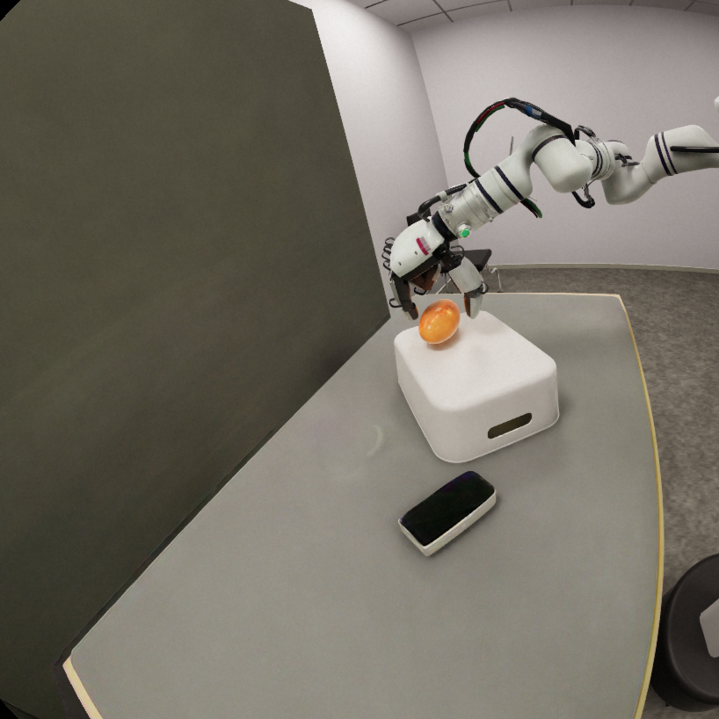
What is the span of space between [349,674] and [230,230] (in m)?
0.75

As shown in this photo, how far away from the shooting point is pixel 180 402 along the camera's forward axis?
1.920ft

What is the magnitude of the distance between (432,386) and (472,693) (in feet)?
1.20

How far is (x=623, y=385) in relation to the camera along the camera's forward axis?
0.46 m

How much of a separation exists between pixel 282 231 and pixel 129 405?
51.9cm

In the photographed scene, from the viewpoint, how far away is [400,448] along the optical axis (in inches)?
19.60

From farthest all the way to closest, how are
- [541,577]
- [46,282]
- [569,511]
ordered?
[46,282] → [569,511] → [541,577]

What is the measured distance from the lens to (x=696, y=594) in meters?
0.43

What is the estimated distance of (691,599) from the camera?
428 millimetres

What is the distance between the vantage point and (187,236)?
0.57 m

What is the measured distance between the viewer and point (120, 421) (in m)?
0.48

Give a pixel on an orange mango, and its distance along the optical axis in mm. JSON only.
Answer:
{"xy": [443, 314], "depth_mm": 525}

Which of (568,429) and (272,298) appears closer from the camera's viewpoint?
(568,429)

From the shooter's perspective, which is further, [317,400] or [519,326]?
[519,326]

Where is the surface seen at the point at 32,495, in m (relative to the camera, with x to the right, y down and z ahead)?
(-0.493, 0.199, 0.333)

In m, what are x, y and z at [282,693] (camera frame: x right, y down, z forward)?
(-0.080, 0.319, 0.221)

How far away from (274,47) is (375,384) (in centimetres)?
92.6

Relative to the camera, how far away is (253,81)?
635 mm

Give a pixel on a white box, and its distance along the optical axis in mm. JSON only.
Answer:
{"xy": [482, 389], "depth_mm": 420}
